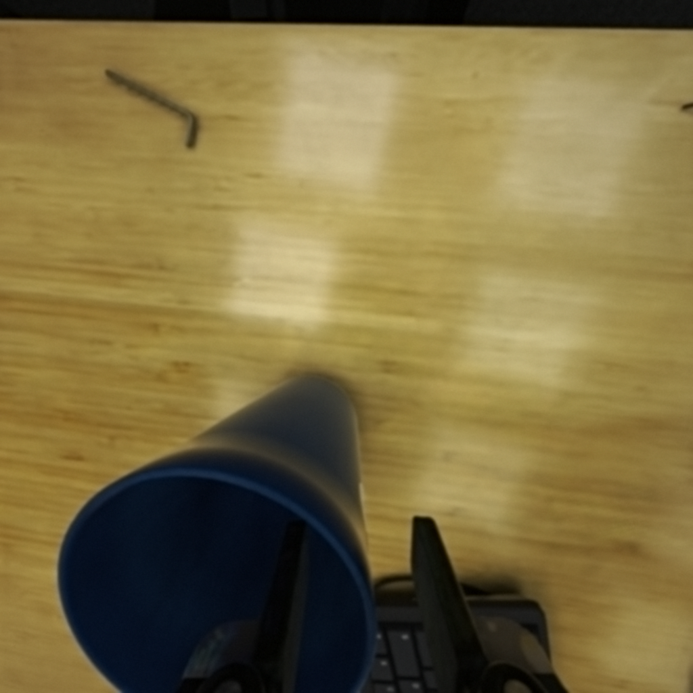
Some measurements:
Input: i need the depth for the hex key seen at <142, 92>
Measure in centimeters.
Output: It's about 16.1 centimeters away.
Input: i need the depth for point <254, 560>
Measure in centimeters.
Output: It's about 12.8 centimeters away.
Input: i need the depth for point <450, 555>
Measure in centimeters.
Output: It's about 20.1 centimeters away.
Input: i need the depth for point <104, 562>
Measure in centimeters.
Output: It's about 8.8 centimeters away.
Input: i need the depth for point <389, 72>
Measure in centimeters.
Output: It's about 15.0 centimeters away.
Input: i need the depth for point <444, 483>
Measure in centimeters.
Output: It's about 19.1 centimeters away.
